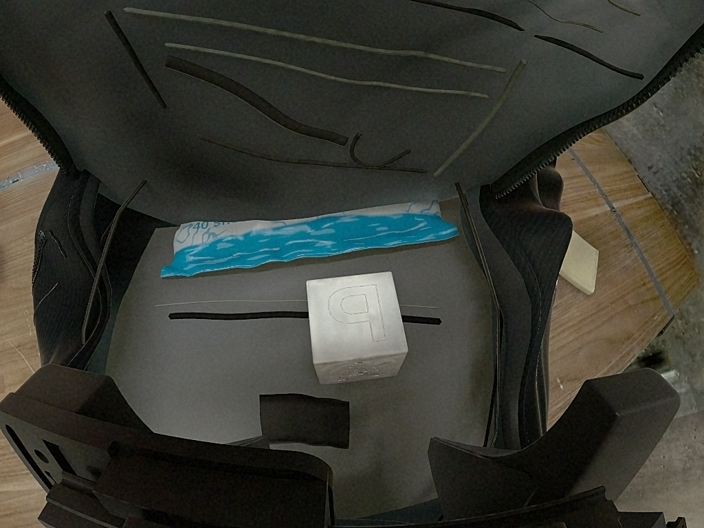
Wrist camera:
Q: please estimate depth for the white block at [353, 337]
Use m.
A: roughly 0.191 metres
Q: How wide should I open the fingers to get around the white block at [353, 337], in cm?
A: roughly 5.2 centimetres
